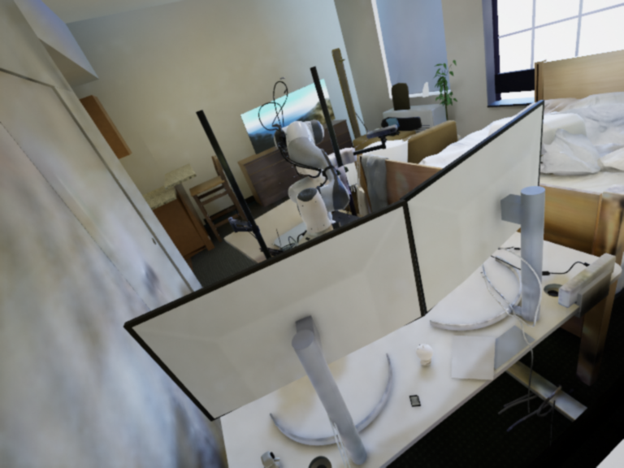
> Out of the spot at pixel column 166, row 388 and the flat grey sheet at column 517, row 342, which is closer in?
The flat grey sheet at column 517, row 342.
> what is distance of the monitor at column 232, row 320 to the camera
609 mm.
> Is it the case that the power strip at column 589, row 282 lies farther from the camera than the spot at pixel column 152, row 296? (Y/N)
N.
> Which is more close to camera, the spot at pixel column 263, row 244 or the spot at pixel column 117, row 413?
The spot at pixel column 117, row 413.
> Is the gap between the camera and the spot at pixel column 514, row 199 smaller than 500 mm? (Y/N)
N.
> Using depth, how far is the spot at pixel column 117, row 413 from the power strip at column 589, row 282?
1416 mm.
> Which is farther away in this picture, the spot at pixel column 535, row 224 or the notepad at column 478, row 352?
The notepad at column 478, row 352.
